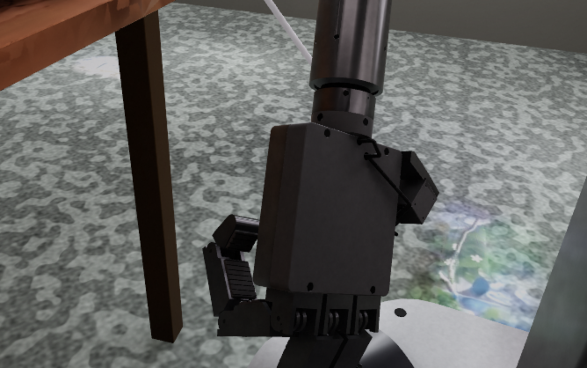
Input: Tell me if the white cable at (291, 35) is beyond 400mm from the camera. (Y/N)
Output: Y
Input: Say how much deeper point (142, 205) sits than point (286, 326). (Unit: millimetres)
Output: 589
Input: Depth reading at point (337, 182) in millimetres?
Output: 366
Input: Checking: how far is point (339, 87) from my camera right now in millimetres?
Output: 375
Input: The white cable at (291, 35) is how far from point (337, 182) in millimetres?
Output: 183
Input: At what distance from the camera does point (561, 334) appear in millimetres?
Output: 244
Input: How far into the scene is point (170, 275), counting from the camera in millimetres?
Output: 1017
